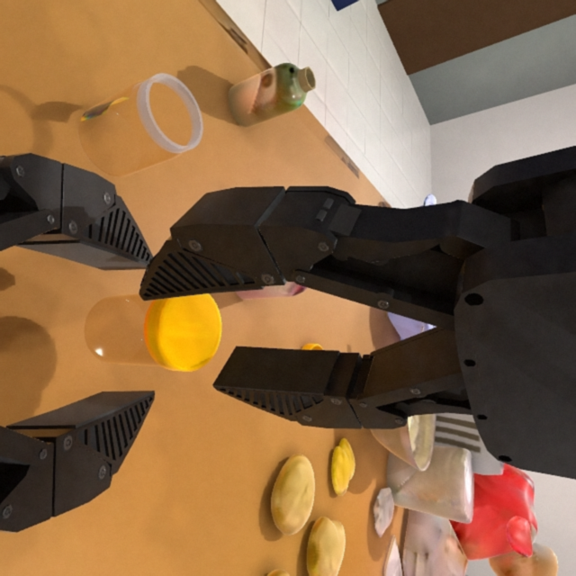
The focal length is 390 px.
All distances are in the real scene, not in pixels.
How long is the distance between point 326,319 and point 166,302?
0.304 m

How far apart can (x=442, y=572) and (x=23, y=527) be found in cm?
72.0

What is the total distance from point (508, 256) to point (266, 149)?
0.337 meters

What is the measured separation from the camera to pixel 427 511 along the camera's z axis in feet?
1.898

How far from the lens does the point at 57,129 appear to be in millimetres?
214

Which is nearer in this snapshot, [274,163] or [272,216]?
[272,216]

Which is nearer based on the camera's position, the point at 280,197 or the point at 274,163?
the point at 280,197

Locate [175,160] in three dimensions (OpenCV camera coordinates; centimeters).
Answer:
(-8.3, -9.4, 28.5)

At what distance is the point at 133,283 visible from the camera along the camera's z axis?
0.248 meters

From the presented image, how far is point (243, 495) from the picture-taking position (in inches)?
12.69

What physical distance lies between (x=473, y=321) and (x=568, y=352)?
2.0 centimetres

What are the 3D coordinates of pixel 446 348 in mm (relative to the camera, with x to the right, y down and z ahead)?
(56, 22, 137)

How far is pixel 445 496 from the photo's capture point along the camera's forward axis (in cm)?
55.2

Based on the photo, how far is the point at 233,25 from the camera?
355mm

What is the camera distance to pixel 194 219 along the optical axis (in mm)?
130

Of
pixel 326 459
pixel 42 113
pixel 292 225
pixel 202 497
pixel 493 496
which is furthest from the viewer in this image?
pixel 493 496

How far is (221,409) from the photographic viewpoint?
0.308 metres
